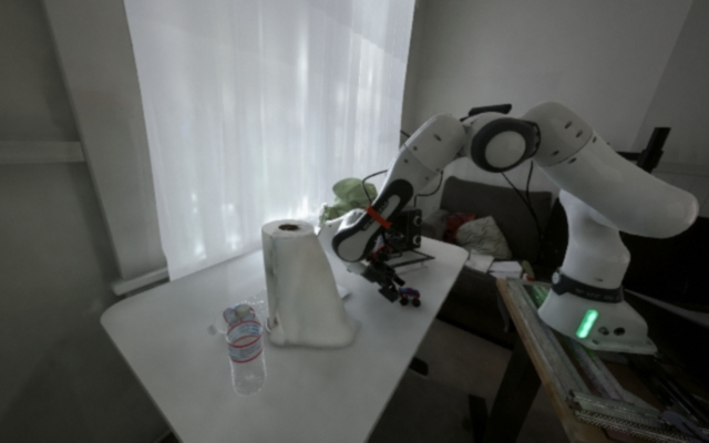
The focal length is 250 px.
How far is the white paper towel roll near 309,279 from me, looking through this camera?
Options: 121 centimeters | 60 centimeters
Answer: 60 centimeters
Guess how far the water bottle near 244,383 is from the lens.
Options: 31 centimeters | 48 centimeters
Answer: 48 centimeters
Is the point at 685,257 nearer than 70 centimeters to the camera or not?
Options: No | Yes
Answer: No
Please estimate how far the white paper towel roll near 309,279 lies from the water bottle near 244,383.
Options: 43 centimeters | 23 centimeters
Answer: 23 centimeters
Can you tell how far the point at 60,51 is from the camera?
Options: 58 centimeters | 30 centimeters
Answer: 58 centimeters
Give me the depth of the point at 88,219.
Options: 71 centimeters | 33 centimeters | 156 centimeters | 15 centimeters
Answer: 71 centimeters
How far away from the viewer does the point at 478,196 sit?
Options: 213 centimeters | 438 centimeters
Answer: 213 centimeters
